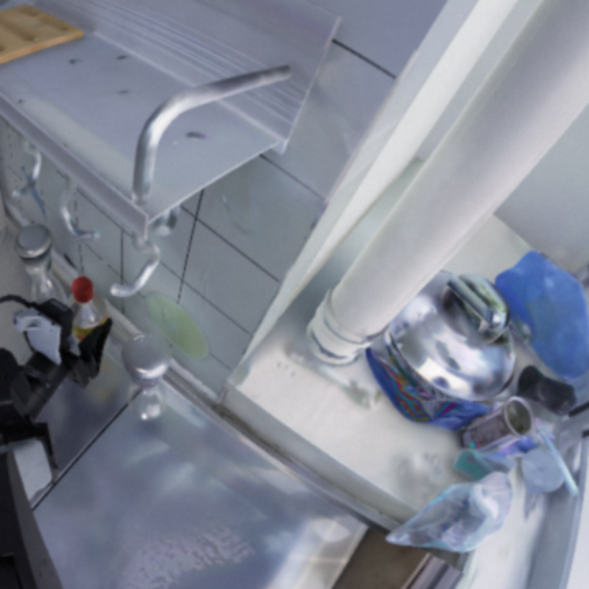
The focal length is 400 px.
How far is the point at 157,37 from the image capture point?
244 millimetres

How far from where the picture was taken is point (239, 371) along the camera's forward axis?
51.2 cm

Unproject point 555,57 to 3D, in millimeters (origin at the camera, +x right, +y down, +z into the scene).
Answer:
(188, -174, 210)

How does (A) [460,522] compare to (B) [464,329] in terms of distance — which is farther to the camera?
(B) [464,329]

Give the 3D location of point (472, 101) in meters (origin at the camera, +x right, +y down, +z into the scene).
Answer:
(0.150, -0.166, 0.289)

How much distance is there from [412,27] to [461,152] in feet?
0.521

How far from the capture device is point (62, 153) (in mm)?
174

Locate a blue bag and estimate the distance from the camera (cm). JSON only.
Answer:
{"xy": [555, 311], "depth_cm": 60.9}

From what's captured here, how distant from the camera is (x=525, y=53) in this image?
0.227 metres

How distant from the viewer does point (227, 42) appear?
22.2cm

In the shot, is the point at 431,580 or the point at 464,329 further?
the point at 464,329

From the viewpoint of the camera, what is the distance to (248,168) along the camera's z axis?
28.3 cm

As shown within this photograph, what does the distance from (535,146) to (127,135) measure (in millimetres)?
299

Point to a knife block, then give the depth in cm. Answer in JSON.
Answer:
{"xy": [375, 578], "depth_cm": 43.6}

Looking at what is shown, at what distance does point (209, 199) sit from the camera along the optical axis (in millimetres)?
326

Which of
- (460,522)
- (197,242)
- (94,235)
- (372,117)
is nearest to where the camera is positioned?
(372,117)

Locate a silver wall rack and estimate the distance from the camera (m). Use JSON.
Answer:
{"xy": [246, 64], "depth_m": 0.227}

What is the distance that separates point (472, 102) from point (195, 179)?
242mm

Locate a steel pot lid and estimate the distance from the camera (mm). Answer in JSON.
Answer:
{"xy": [453, 346], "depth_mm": 529}

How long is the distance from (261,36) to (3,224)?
0.743 metres

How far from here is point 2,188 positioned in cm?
60.2
